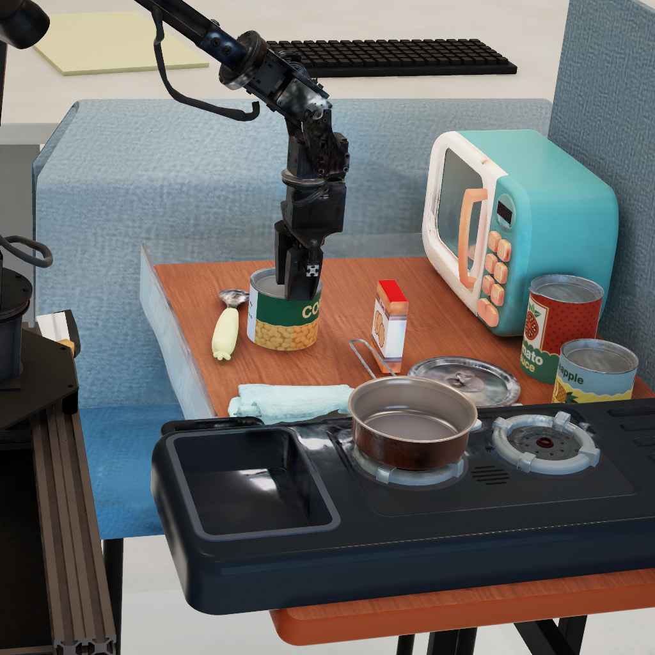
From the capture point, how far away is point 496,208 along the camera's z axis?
1345 mm

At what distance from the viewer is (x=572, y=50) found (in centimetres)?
143.9

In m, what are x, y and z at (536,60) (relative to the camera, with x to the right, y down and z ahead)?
(0.317, -0.405, 2.172)

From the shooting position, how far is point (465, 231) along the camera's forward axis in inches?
54.19

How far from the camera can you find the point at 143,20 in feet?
7.088

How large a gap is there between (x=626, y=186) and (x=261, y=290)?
359 millimetres

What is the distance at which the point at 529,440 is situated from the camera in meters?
1.117

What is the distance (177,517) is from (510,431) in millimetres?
286

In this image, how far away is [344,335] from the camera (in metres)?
1.352

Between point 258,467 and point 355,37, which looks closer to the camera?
point 258,467

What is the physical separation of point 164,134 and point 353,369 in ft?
1.315

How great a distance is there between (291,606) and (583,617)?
65.1 centimetres

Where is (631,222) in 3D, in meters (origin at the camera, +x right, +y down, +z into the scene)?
(0.285, -0.098, 1.343)

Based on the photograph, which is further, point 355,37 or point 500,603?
point 355,37

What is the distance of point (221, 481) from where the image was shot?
42.82 inches

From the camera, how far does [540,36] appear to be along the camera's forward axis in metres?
2.306

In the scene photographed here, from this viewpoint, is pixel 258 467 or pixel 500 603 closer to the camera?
pixel 500 603
